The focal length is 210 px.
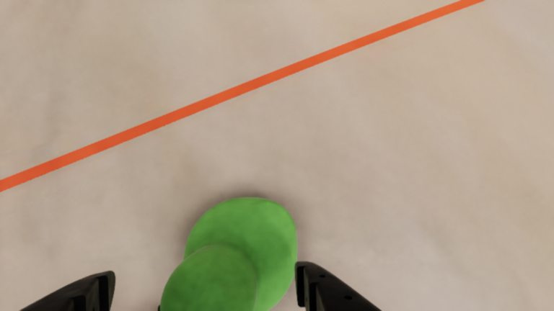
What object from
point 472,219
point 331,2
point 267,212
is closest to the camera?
point 267,212

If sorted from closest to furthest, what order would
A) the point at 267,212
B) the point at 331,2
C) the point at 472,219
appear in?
the point at 267,212
the point at 472,219
the point at 331,2

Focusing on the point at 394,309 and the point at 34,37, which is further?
the point at 34,37

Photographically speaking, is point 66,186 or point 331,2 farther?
point 331,2

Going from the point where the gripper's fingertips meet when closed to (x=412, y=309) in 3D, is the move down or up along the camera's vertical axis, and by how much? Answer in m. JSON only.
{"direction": "down", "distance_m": 0.029}

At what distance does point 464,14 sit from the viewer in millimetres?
121

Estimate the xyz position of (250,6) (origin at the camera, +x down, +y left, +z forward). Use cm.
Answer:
(-8.4, 1.5, 11.8)

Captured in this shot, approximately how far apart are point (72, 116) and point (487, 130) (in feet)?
0.68

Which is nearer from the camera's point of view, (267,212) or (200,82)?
(267,212)

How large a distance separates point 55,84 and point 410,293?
195 millimetres

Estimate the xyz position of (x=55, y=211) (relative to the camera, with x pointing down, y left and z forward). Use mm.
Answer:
(25, 99, 94)

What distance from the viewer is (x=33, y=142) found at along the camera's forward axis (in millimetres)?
100

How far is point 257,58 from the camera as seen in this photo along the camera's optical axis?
112mm

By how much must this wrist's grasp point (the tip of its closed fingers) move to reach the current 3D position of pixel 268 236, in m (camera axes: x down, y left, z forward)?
(-0.009, -0.005, 0.006)

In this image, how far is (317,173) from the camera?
0.10 metres

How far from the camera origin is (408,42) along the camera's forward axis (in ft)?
0.38

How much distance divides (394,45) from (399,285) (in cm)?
12.1

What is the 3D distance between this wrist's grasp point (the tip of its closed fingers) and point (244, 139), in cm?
5.8

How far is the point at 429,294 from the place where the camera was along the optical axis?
3.63 inches

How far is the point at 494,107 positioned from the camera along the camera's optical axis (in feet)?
0.36

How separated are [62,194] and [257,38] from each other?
0.395ft

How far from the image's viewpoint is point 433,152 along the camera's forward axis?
105 millimetres

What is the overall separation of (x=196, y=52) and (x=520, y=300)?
0.19 meters

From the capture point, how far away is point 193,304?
5.1 centimetres

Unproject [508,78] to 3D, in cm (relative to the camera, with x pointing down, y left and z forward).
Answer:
(-4.2, -12.6, 11.4)

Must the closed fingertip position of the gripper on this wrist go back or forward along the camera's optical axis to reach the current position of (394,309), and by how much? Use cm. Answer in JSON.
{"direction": "forward", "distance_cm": 2.1}

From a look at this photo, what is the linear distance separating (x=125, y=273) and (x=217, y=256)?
0.06 m
